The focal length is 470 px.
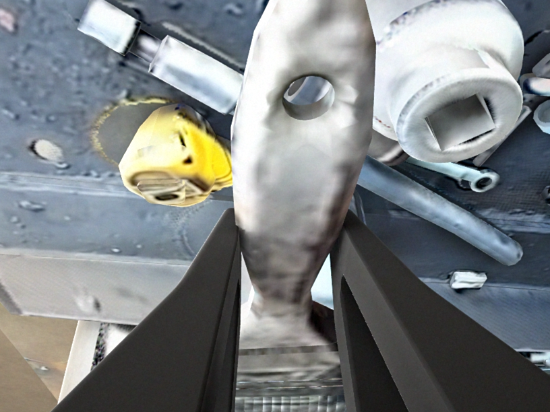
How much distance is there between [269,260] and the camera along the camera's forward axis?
3.84 inches

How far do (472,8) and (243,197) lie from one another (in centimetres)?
12.4

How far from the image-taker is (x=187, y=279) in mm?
72

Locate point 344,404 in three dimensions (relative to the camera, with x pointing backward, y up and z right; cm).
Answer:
(-16.4, -6.8, 2.4)

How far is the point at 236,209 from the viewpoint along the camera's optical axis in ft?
0.289

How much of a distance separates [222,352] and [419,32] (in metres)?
0.139

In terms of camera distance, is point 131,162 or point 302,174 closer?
point 302,174

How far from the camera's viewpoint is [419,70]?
0.163 m

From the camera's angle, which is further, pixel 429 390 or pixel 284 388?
pixel 284 388

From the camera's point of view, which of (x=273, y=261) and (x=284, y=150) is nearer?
(x=284, y=150)

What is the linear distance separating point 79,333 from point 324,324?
274mm

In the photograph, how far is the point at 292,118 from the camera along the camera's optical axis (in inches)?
2.93

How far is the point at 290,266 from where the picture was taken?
100mm

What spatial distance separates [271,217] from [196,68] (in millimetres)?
148

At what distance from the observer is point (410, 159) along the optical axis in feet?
0.903

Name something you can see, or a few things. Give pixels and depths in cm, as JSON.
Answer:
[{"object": "small spanner", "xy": [479, 175], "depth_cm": 28.8}, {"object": "large socket", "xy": [422, 58], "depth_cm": 16.5}, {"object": "yellow tape measure", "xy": [180, 169], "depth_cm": 23.3}]

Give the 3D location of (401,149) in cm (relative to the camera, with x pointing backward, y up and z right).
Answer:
(-23.5, 2.8, 6.2)

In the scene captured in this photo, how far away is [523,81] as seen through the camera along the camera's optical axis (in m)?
0.236
